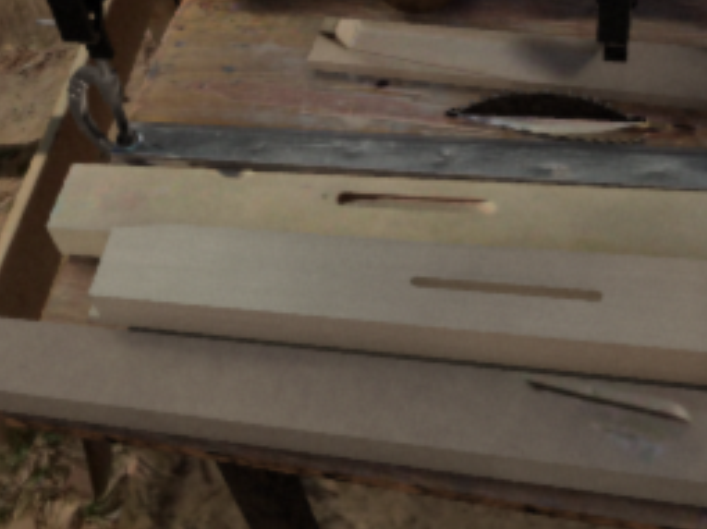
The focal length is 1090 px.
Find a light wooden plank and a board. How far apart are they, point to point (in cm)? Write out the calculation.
Light wooden plank: at (456, 292), depth: about 88.7 cm
Board: at (278, 402), depth: about 90.3 cm
Offset in the image plane: about 17.1 cm
Depth offset = 90.3 - 88.7 = 1.6 cm
Straight-line distance = sqrt(offset in the image plane^2 + depth offset^2) = sqrt(17.1^2 + 1.6^2) = 17.2 cm
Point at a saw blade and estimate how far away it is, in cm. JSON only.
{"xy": [553, 109], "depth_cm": 108.1}
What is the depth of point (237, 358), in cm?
94.0
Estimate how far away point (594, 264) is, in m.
0.875
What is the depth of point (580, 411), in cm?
84.0
